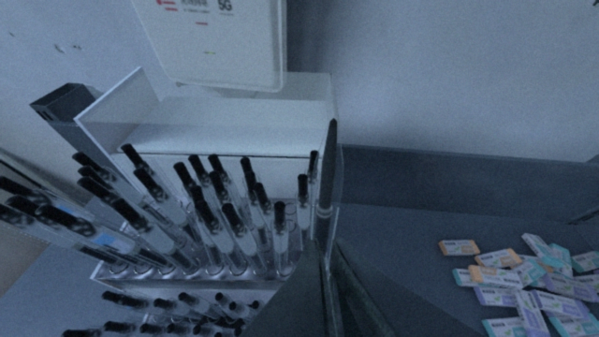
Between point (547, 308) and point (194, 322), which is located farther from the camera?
point (547, 308)

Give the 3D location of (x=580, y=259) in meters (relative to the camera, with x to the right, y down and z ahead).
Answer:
(0.444, 0.144, 0.322)

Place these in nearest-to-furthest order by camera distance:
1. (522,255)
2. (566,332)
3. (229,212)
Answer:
(229,212) → (566,332) → (522,255)

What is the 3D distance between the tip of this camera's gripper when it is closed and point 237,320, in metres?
0.200

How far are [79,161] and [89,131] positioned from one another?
56 mm

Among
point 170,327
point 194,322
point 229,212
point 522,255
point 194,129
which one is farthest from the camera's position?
point 522,255

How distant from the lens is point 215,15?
0.220 meters

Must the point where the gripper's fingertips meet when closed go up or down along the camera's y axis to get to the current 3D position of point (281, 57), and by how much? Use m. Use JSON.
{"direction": "up", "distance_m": 0.171}

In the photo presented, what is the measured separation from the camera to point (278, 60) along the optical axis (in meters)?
0.253

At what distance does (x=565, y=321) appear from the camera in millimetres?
267

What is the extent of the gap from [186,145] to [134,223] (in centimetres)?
8.6

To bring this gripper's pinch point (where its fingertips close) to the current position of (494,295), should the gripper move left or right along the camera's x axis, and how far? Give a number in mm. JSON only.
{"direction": "right", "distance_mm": 263}

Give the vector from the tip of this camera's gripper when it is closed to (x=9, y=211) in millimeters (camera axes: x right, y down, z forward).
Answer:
(-160, -13, 18)

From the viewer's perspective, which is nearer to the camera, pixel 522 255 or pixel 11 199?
pixel 11 199

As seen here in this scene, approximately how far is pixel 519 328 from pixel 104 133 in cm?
50.7

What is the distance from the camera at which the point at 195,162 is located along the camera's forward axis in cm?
11.5

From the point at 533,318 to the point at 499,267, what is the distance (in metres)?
0.064

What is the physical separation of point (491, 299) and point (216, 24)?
497 millimetres

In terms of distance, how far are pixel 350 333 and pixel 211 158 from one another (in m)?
0.101

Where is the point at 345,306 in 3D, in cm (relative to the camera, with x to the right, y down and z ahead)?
(1.6, 4.8, 7.0)

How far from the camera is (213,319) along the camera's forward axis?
220 mm

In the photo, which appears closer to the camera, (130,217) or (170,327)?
(130,217)

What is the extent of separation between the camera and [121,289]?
0.607 ft

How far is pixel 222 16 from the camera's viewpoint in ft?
0.721

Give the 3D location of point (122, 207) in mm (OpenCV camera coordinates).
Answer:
(-82, 18, 95)

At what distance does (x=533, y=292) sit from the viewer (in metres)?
0.283

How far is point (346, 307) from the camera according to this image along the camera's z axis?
0.070m
